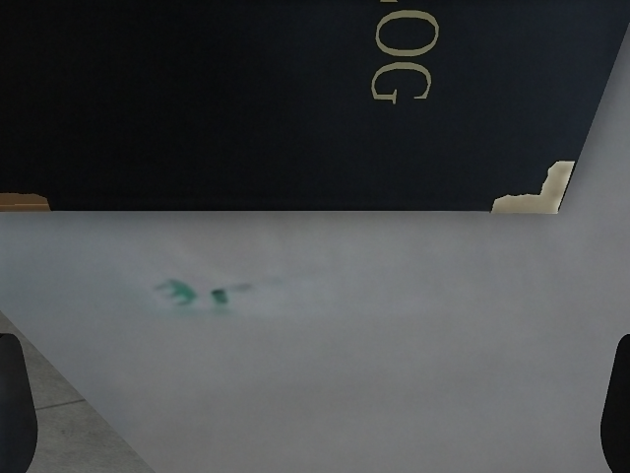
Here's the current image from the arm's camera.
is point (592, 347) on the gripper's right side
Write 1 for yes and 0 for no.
1
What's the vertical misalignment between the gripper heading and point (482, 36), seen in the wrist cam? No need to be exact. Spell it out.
Up: four centimetres.
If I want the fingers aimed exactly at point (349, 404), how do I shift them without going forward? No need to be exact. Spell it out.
Right: two centimetres, down: seventeen centimetres.
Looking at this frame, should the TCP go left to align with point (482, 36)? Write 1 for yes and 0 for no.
0
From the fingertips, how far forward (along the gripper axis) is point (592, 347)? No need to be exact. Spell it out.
Twenty centimetres.
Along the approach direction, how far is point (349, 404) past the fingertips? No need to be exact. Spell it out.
Twenty-one centimetres.
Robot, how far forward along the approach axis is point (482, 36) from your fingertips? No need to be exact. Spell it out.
Eleven centimetres.
